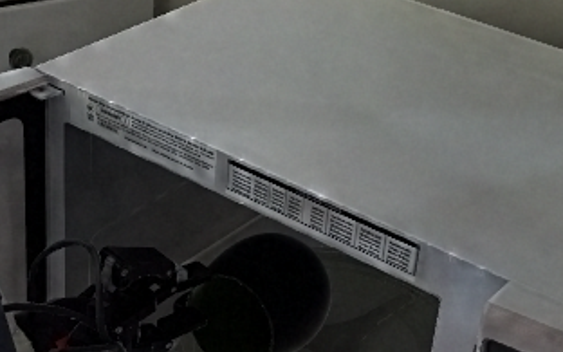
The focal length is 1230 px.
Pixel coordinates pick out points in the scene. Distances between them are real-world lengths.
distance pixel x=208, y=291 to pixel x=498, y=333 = 402 mm
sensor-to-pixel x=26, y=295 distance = 1034 mm
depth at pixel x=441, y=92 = 984 mm
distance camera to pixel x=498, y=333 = 736 mm
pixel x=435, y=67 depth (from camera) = 1024 mm
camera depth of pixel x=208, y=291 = 1089 mm
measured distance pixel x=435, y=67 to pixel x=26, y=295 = 392 mm
